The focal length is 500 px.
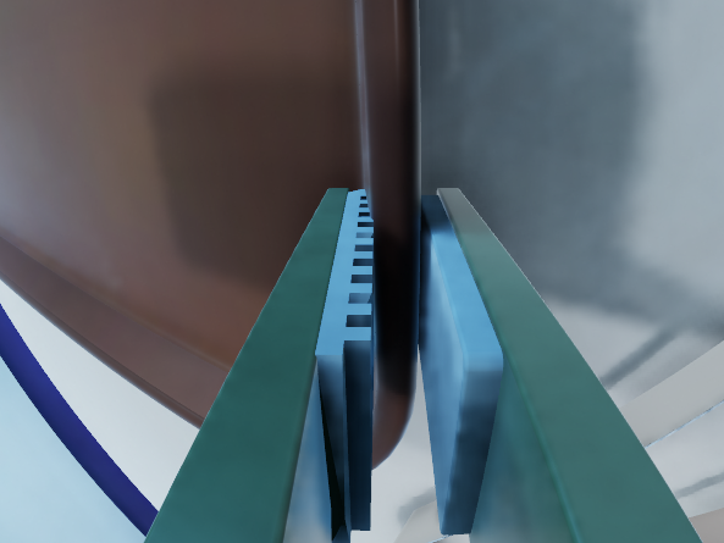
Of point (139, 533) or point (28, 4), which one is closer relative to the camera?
point (28, 4)

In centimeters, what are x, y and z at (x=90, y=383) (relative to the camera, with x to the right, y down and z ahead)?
(-18.9, 8.2, 31.2)

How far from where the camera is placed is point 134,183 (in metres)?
0.118

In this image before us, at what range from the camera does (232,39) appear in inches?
3.14

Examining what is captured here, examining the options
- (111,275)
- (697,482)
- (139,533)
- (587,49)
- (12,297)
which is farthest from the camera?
(139,533)

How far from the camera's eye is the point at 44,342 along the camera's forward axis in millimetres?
341

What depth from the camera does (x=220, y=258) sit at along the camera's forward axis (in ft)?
0.368

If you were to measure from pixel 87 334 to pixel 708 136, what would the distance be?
185 mm

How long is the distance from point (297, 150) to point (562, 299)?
6.2 cm

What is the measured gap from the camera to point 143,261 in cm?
13.4

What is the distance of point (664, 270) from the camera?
8.5 centimetres

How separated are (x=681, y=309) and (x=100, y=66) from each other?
0.466ft

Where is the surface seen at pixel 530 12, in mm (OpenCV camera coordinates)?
(30, -45, 76)

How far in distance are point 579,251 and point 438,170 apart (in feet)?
0.109

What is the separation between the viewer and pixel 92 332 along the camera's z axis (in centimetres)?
15.7

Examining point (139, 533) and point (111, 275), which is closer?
point (111, 275)

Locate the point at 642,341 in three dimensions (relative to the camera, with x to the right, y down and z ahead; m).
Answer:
(0.059, 0.016, 0.094)

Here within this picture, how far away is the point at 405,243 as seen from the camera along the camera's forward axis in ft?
0.204

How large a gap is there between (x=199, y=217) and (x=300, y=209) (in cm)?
3.2

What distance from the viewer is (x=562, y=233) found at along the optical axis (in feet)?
0.306

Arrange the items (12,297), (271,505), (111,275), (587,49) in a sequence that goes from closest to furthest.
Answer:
(271,505) < (587,49) < (111,275) < (12,297)

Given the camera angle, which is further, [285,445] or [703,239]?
[703,239]

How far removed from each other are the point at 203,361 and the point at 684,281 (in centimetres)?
12.2
